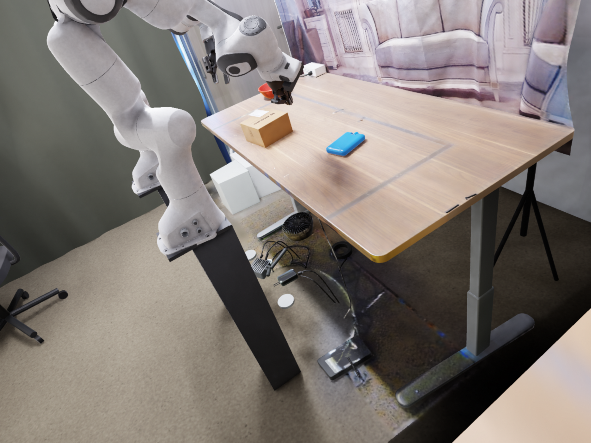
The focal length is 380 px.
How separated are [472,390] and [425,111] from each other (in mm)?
1075

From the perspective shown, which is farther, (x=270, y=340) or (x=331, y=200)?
(x=270, y=340)

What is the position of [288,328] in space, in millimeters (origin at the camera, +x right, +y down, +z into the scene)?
(-34, 538, 1880)

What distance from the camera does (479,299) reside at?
128.7cm

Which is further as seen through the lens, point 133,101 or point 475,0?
point 475,0

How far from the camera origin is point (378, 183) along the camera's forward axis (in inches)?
44.39

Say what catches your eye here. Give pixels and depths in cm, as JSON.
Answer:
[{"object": "brown cardboard package", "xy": [262, 134], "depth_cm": 149.9}, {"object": "floor fan", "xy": [301, 226], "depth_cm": 236.1}]

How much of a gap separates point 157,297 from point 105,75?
5.752ft

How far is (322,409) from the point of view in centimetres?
152.3

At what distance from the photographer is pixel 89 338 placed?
219.9 cm

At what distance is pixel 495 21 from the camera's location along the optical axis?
1131 mm

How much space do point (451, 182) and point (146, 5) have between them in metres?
0.873

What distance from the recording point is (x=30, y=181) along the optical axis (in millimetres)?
2703

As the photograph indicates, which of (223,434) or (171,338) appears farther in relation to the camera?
(171,338)

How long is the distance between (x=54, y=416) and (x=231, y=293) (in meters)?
1.319

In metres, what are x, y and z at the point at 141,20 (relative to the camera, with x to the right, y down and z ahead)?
(-1.091, -1.426, 2.668)

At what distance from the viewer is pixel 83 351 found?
2132mm

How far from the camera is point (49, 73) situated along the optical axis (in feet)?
8.237
